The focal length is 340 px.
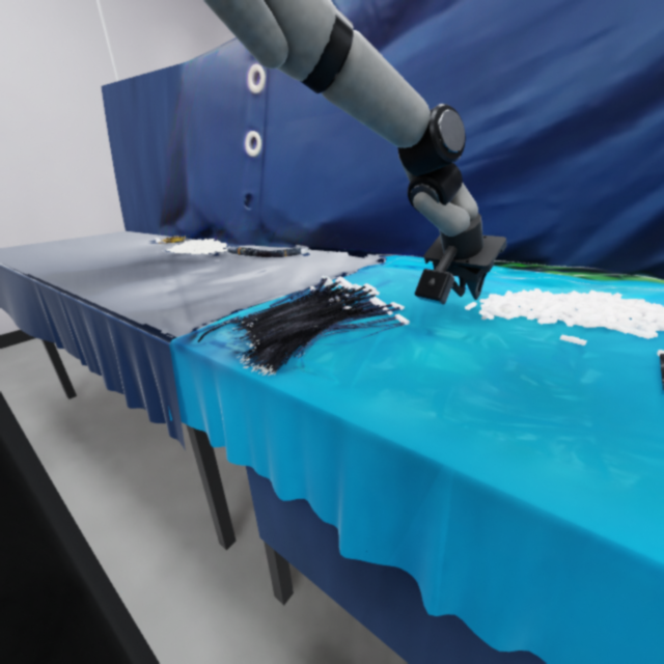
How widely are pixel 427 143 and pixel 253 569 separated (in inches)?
41.90

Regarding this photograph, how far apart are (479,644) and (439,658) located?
0.280 ft

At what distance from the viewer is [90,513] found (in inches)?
43.26

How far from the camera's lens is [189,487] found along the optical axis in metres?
1.176

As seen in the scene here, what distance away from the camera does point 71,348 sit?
91.0cm

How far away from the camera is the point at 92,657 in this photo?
0.105 metres

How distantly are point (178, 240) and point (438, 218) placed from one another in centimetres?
120.4

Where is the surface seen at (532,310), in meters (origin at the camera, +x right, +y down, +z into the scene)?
(0.327, -0.035, 0.548)

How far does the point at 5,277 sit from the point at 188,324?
3.342 feet

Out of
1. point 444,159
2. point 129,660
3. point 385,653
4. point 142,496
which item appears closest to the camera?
point 129,660

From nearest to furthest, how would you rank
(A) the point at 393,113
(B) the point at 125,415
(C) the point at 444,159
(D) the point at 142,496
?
(A) the point at 393,113 → (C) the point at 444,159 → (D) the point at 142,496 → (B) the point at 125,415

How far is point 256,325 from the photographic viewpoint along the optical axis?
0.527 meters

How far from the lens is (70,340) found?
892 millimetres

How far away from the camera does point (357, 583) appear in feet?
1.442

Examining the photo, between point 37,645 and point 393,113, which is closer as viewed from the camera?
point 37,645

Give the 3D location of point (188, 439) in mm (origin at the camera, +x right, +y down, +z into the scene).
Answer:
(-596, 445, 1396)

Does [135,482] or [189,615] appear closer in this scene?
[189,615]

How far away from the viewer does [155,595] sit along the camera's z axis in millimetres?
871

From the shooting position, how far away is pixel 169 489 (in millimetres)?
1172

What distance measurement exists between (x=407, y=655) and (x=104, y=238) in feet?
6.055

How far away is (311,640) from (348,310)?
0.773 metres

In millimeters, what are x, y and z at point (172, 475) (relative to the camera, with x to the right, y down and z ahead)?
(-579, 523, 1226)

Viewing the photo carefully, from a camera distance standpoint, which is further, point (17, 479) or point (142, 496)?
point (142, 496)
